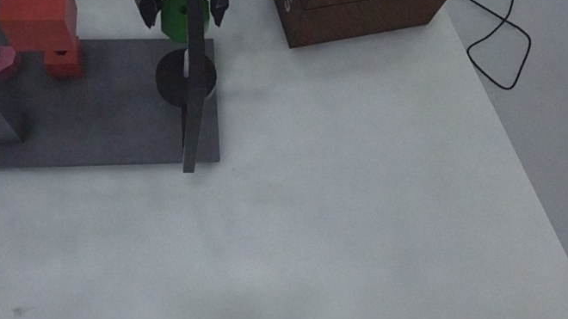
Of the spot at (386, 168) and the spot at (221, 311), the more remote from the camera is the spot at (386, 168).
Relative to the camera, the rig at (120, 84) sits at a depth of 54.4 cm.
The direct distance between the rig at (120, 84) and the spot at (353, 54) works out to 26.1 cm.
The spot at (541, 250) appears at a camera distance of 58.1 cm.
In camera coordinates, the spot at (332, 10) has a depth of 54.8 cm.
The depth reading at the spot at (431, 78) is 62.4 cm.
